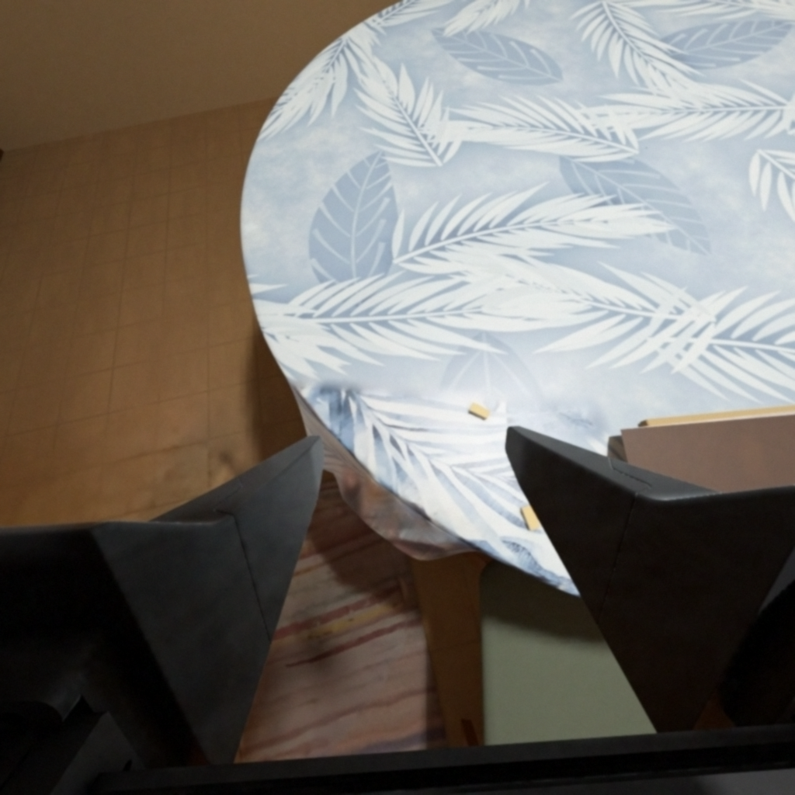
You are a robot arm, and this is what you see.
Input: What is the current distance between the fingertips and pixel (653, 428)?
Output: 0.247 metres
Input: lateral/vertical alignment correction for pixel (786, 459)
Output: 0.207 metres right, 0.034 metres down
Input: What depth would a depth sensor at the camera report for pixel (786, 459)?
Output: 0.162 metres
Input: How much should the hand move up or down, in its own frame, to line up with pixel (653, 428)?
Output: 0.056 metres down
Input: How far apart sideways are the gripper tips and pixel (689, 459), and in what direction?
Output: 0.210 metres right
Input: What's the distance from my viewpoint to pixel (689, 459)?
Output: 0.218 metres
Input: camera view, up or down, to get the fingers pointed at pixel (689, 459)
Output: down
